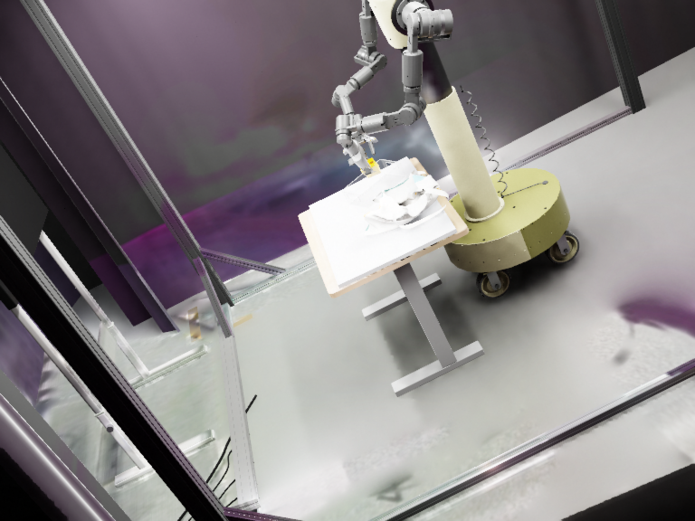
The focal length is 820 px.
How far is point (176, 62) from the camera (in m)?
4.414
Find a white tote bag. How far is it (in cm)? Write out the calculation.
Pixel: (400, 203)
Edges: (364, 231), (437, 184)
Size in the image = √((437 - 364)² + (231 - 184)²) = 87 px
Actual size ≈ 35.7 cm
Depth = focal length × actual size / size in the image = 820 × 35.7 / 87 = 336.5 cm
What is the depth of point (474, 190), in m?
3.610
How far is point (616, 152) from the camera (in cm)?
435.8
